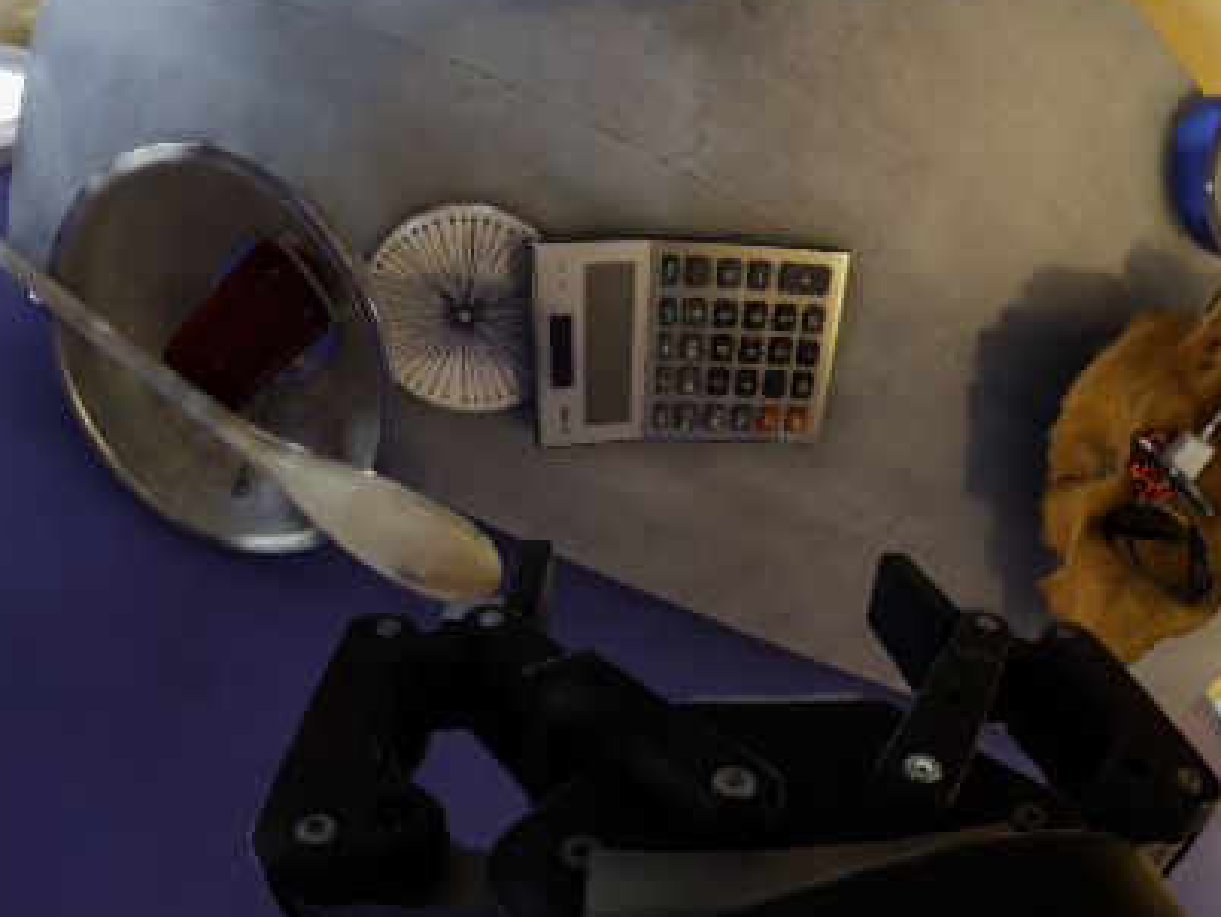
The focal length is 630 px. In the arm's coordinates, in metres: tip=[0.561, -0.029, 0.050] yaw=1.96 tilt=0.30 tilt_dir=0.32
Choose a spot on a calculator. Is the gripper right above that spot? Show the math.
Calculator: pixel (687, 353)
Where the gripper would land: (685, 357)
Gap right in the picture: about 0.001 m
Gap up in the picture: about 0.002 m
Picture right, in the arm's axes = (cos(yaw), sin(yaw)) = (cos(1.96), sin(1.96)) = (-0.379, 0.925)
Picture up, in the arm's axes = (-sin(yaw), cos(yaw)) = (-0.925, -0.379)
Move = gap right * picture right + gap up * picture up = 0.001 * (-0.379, 0.925) + 0.002 * (-0.925, -0.379) = (-0.002, 0.000) m
Target = tip + move = (0.561, -0.029) + (-0.002, 0.000) = (0.559, -0.029) m
Distance to move = sqrt((-0.002)^2 + 0.000^2) = 0.002 m
Lined up (within 0.02 m)? 0.002 < 0.02, so yes
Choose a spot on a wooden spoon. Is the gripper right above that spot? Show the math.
Wooden spoon: pixel (466, 569)
Where the gripper would land: (685, 357)
Gap right in the picture: about -0.092 m
Gap up in the picture: about -0.077 m
Picture right, in the arm's axes = (cos(yaw), sin(yaw)) = (cos(1.96), sin(1.96)) = (-0.379, 0.925)
Picture up, in the arm's axes = (-sin(yaw), cos(yaw)) = (-0.925, -0.379)
Move = gap right * picture right + gap up * picture up = -0.092 * (-0.379, 0.925) + (-0.077) * (-0.925, -0.379) = (0.106, -0.056) m
Target = tip + move = (0.561, -0.029) + (0.106, -0.056) = (0.667, -0.085) m
Distance to move = sqrt(0.106^2 + (-0.056)^2) = 0.120 m
Lined up (within 0.02 m)? 0.120 >= 0.02, so no
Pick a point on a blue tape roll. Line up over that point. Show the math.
Blue tape roll: pixel (1198, 204)
Where the gripper would land: (685, 357)
Gap right in the picture: about 0.270 m
Gap up in the picture: about 0.125 m
Picture right, in the arm's axes = (cos(yaw), sin(yaw)) = (cos(1.96), sin(1.96)) = (-0.379, 0.925)
Picture up, in the arm's axes = (-sin(yaw), cos(yaw)) = (-0.925, -0.379)
Move = gap right * picture right + gap up * picture up = 0.270 * (-0.379, 0.925) + 0.125 * (-0.925, -0.379) = (-0.218, 0.202) m
Target = tip + move = (0.561, -0.029) + (-0.218, 0.202) = (0.343, 0.173) m
Distance to move = sqrt((-0.218)^2 + 0.202^2) = 0.297 m
Lined up before moving (within 0.02 m)? 0.297 >= 0.02, so no
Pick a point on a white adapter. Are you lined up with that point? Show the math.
White adapter: pixel (1189, 460)
Where the gripper would land: (685, 357)
Gap right in the picture: about 0.341 m
Gap up in the picture: about -0.025 m
Picture right, in the arm's axes = (cos(yaw), sin(yaw)) = (cos(1.96), sin(1.96)) = (-0.379, 0.925)
Picture up, in the arm's axes = (-sin(yaw), cos(yaw)) = (-0.925, -0.379)
Move = gap right * picture right + gap up * picture up = 0.341 * (-0.379, 0.925) + (-0.025) * (-0.925, -0.379) = (-0.106, 0.325) m
Target = tip + move = (0.561, -0.029) + (-0.106, 0.325) = (0.455, 0.296) m
Distance to move = sqrt((-0.106)^2 + 0.325^2) = 0.342 m
Lined up (within 0.02 m)? 0.342 >= 0.02, so no
